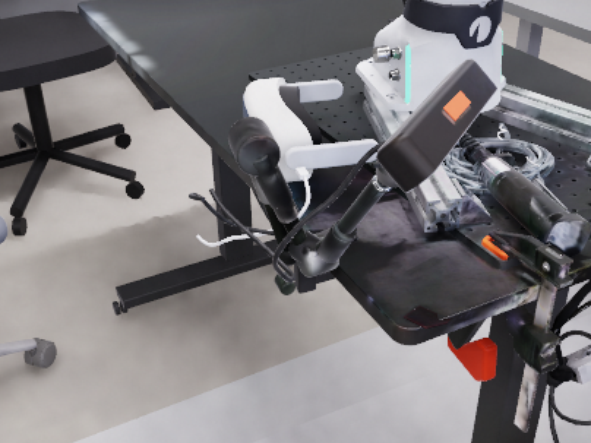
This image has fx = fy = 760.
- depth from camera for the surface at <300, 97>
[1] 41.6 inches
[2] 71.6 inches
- 1
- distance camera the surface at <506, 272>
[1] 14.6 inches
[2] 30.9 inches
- 2
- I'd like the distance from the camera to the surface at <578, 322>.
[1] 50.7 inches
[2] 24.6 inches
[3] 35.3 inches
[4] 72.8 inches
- 4
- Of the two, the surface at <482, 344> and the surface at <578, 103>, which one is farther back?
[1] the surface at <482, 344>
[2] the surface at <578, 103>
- 2
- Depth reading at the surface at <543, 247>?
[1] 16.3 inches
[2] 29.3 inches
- 2
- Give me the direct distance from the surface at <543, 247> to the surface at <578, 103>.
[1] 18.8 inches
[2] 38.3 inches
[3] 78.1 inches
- 1
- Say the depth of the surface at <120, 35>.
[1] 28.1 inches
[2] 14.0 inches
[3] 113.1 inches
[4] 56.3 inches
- 4
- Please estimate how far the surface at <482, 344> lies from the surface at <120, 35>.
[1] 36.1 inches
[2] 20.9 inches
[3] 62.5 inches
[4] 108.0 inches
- 1
